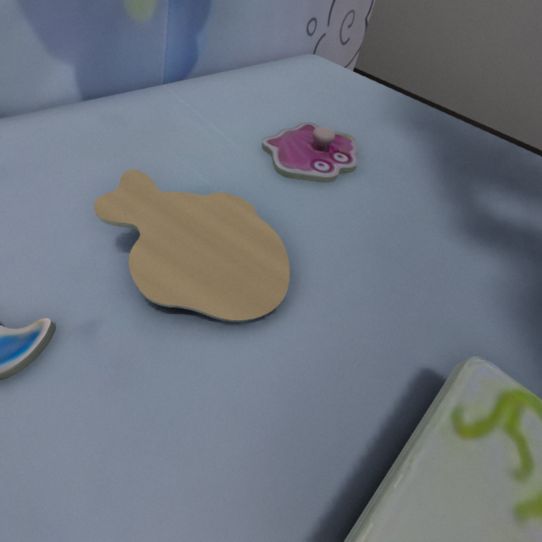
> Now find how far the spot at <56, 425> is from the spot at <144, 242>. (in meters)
0.057 metres.
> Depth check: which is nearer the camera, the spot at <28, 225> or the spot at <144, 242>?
The spot at <144, 242>.
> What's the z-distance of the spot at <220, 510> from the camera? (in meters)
0.073 metres.
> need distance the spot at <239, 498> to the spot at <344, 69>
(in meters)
0.336 metres.
